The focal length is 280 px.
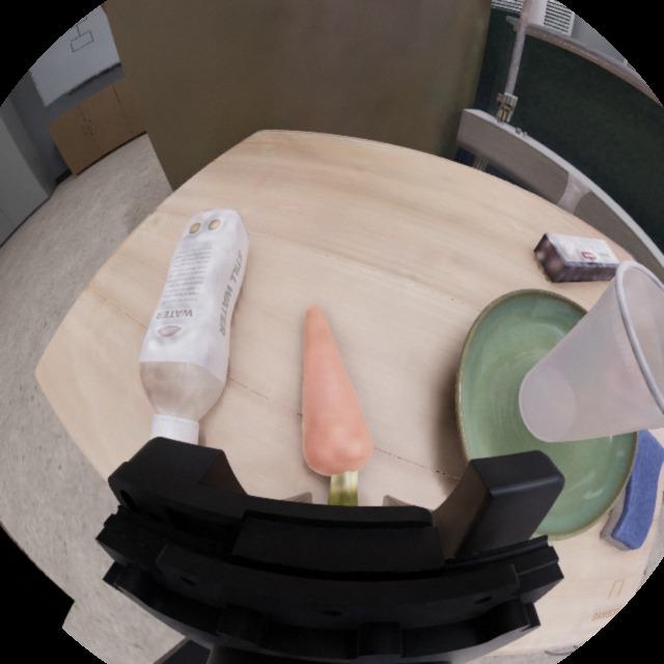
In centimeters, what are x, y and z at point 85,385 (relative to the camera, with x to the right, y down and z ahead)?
(-25.7, 5.6, 20.4)

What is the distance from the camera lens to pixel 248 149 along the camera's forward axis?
0.40 metres

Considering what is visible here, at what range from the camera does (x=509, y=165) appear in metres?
0.58

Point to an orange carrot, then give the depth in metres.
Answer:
(329, 393), 0.163 metres

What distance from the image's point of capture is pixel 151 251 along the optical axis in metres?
0.29

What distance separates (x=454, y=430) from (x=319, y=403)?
0.10 meters

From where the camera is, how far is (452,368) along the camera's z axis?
0.20 m

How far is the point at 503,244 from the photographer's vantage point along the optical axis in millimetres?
271

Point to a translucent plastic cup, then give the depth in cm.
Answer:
(606, 383), 8.5 cm

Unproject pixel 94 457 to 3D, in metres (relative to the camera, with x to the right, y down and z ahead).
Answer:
(-0.219, 0.116, 0.170)

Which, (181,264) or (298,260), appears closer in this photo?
(181,264)

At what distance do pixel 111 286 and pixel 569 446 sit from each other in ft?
1.66

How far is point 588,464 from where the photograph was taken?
0.464 feet

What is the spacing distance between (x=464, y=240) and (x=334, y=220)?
0.15 metres

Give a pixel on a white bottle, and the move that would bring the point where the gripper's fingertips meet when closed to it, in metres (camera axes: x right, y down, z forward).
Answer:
[203,316], offset (-0.095, -0.106, 0.035)

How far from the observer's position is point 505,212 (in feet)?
0.99

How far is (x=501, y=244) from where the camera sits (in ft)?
0.89

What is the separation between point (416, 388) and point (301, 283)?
135 millimetres

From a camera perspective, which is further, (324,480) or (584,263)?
(584,263)

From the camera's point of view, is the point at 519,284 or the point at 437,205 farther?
the point at 437,205
